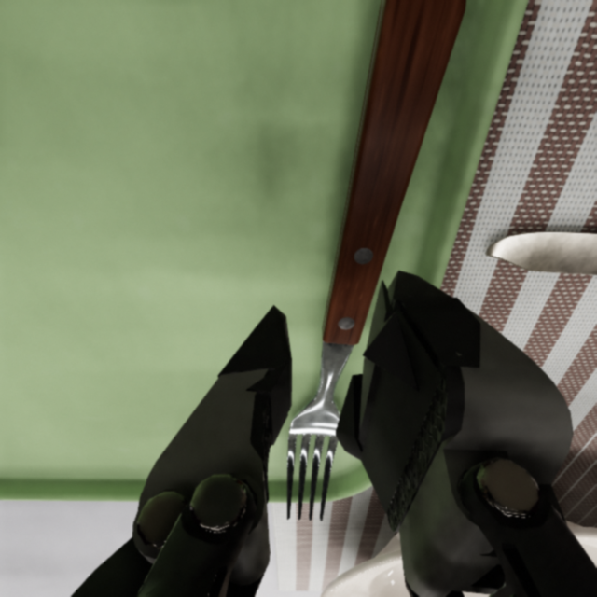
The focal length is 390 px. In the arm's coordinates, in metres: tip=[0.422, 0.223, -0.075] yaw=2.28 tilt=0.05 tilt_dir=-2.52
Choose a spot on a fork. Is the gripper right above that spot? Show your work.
Fork: pixel (403, 67)
Going straight down, the gripper lands at: (315, 279)
Offset right in the picture: about 0.017 m
Offset up in the picture: about 0.061 m
Picture right, in the arm's axes = (cos(yaw), sin(yaw)) = (cos(2.28), sin(2.28)) = (-0.651, 0.759)
Picture up, in the arm's axes = (-sin(yaw), cos(yaw)) = (-0.759, -0.651)
Move = offset right * picture right + offset up * picture up = 0.017 * (-0.651, 0.759) + 0.061 * (-0.759, -0.651) = (-0.057, -0.027) m
Target = tip + move = (0.422, 0.223) + (-0.057, -0.027) = (0.365, 0.196) m
Distance to move = sqrt((-0.057)^2 + (-0.027)^2) = 0.063 m
Lined up (within 0.02 m)? 0.063 >= 0.02, so no
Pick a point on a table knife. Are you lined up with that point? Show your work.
Table knife: pixel (520, 250)
Going straight down, the gripper lands at: (315, 279)
Offset right in the picture: about 0.063 m
Offset up in the picture: about 0.010 m
Picture right, in the arm's axes = (cos(yaw), sin(yaw)) = (cos(2.28), sin(2.28)) = (-0.651, 0.759)
Picture up, in the arm's axes = (-sin(yaw), cos(yaw)) = (-0.759, -0.651)
Move = offset right * picture right + offset up * picture up = 0.063 * (-0.651, 0.759) + 0.010 * (-0.759, -0.651) = (-0.049, 0.041) m
Target = tip + move = (0.422, 0.223) + (-0.049, 0.041) = (0.373, 0.264) m
Distance to move = sqrt((-0.049)^2 + 0.041^2) = 0.064 m
Lined up (within 0.02 m)? 0.064 >= 0.02, so no
